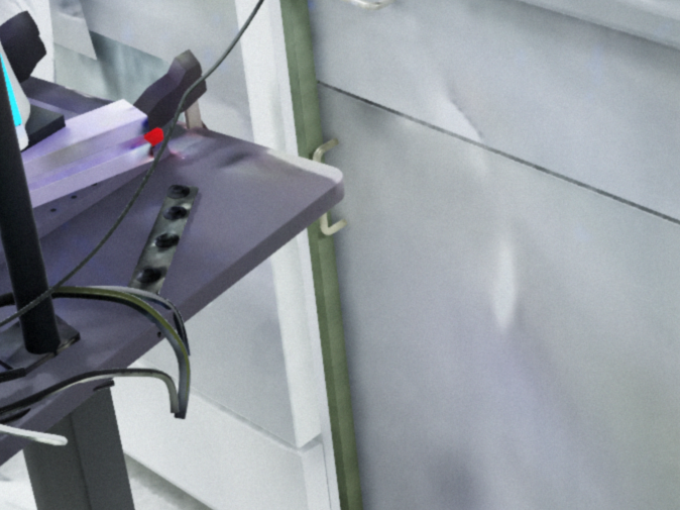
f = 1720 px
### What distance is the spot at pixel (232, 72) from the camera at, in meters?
1.74 meters.

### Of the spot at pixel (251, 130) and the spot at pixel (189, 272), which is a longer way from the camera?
The spot at pixel (251, 130).

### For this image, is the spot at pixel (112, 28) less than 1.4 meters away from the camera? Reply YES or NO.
NO.

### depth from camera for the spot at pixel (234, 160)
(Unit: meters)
1.57 meters.

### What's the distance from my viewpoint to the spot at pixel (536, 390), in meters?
1.74 meters.

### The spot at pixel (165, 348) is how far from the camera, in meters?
2.11 meters.

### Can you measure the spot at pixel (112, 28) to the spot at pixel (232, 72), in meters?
0.19 meters.

